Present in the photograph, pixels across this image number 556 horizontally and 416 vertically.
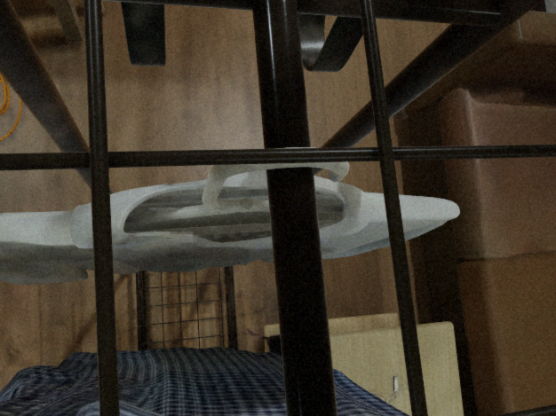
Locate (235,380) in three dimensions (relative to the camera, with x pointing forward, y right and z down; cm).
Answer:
(60.5, -6.0, 24.4)

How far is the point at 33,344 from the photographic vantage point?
1.386 metres

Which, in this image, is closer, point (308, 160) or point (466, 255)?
point (308, 160)

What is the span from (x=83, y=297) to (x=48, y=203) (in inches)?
13.48

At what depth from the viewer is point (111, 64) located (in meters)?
1.585

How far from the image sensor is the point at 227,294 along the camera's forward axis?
1527 millimetres

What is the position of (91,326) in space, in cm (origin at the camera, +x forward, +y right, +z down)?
(143.6, -62.3, 39.8)

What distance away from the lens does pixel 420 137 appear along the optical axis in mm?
1649

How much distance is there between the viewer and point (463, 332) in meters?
1.449

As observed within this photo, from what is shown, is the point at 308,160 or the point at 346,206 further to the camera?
the point at 346,206

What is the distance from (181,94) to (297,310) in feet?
5.272

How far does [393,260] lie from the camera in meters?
0.082

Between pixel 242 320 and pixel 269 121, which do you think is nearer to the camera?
pixel 269 121

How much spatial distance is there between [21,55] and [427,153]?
180 millimetres

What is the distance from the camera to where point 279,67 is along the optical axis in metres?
0.152

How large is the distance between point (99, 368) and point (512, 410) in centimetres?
150.9

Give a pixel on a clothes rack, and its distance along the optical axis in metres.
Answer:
(297, 36), 0.158 metres

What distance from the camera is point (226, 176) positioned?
0.149 metres
